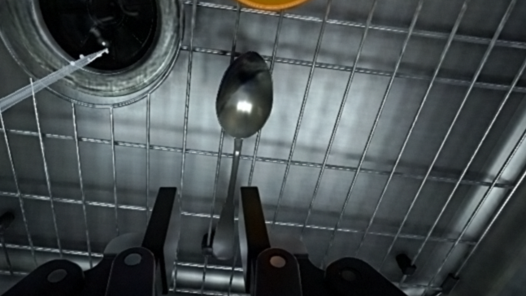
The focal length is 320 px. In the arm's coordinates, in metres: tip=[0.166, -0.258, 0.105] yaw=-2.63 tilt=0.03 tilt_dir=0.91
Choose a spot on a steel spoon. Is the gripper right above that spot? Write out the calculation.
Steel spoon: at (243, 80)
Where the gripper would land: (217, 107)
Gap right in the picture ≈ 0.018 m
Gap up in the picture ≈ 0.029 m
Picture right, in the arm's axes = (cos(yaw), sin(yaw)) = (cos(-2.63), sin(-2.63)) = (-0.872, -0.490)
Picture up, in the arm's axes = (-sin(yaw), cos(yaw)) = (0.490, -0.872)
Move = gap right × picture right + gap up × picture up = 0.018 × (-0.872, -0.490) + 0.029 × (0.490, -0.872) = (-0.001, -0.034) m
Target = tip + move = (0.166, -0.258) + (-0.001, -0.034) = (0.165, -0.292) m
Distance to move = √((-0.001)² + (-0.034)²) = 0.034 m
Lined up (within 0.02 m)? 0.034 ≥ 0.02, so no
